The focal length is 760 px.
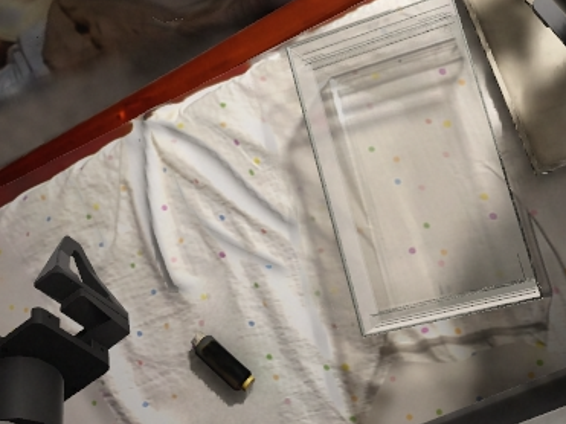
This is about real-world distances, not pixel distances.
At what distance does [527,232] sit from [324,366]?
21.0cm

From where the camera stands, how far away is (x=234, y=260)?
2.339 ft

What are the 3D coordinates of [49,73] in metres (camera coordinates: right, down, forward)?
(-0.380, -0.224, 1.215)

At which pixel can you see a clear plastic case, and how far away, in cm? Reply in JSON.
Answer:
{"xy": [365, 112], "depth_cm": 59.8}

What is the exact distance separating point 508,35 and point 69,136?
1.490 feet

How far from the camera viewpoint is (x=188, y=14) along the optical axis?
88.1 centimetres

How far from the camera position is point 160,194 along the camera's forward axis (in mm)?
726

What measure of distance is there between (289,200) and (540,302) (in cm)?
22.9

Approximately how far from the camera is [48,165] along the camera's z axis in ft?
2.55

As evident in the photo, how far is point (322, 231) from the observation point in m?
0.69

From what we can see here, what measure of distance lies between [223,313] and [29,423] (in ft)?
0.97

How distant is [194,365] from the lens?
0.72 metres

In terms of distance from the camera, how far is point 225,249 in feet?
2.35

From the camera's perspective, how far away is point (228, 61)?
2.467 ft

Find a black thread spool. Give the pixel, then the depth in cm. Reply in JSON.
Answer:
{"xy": [208, 345], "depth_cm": 69.8}

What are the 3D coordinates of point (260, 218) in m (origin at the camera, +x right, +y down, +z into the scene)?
(-0.022, 0.006, 0.706)
